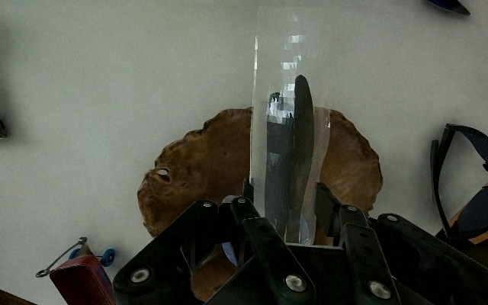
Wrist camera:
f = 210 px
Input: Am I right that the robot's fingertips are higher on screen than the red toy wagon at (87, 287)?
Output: yes
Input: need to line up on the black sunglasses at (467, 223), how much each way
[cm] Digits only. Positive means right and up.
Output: 23.2, -7.6
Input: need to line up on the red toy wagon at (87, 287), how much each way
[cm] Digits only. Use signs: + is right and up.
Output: -23.0, -16.3
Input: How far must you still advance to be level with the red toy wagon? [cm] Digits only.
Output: 5.3
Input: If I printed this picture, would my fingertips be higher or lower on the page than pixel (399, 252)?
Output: higher
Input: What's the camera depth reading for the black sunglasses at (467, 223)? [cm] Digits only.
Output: 25.0
